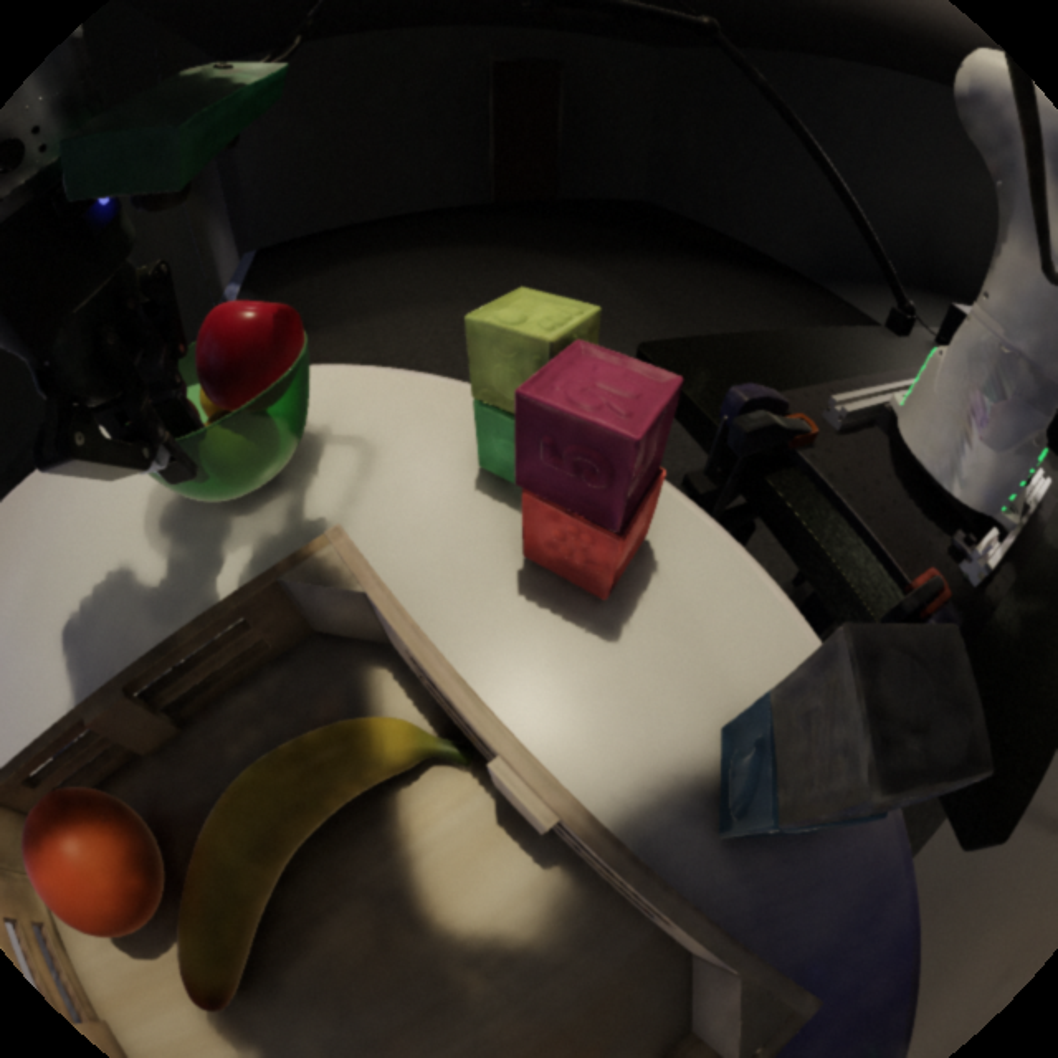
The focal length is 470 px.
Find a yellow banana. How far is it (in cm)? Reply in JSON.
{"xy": [346, 754], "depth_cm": 15.2}
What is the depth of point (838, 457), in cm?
35.9
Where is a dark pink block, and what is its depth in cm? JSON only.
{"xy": [576, 425], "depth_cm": 17.5}
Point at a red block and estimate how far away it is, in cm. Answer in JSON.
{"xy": [602, 551], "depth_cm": 21.7}
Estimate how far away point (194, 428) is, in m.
0.214
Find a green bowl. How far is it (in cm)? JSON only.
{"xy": [268, 443], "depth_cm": 24.9}
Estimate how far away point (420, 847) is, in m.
0.158
